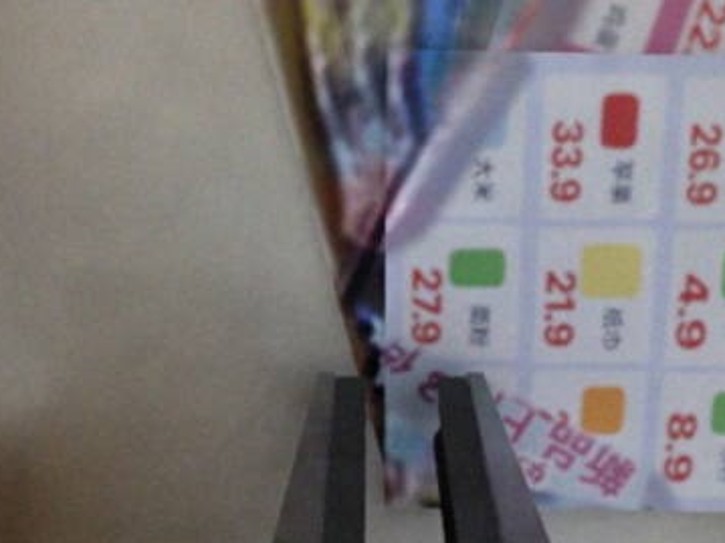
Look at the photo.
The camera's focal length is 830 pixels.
1. I'd like to know which is nearer the camera: point <336, 81> or point <487, 517>. Answer in JSON.
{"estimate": "point <487, 517>"}
2. If you measured straight from point <435, 305> to point <639, 315> with a ruler, what would you get (centimeters)? A rough figure will do. Answer in JSON.
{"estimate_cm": 5}
3. dist point <659, 241> to point <390, 382> (centimeters)? A rough figure will do. Answer in JSON.
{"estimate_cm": 8}
4. Give the 3D distance separating point <336, 81> and point <437, 39>. Measure in centimeters. A rough figure will do. Answer in JSON.
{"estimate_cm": 3}
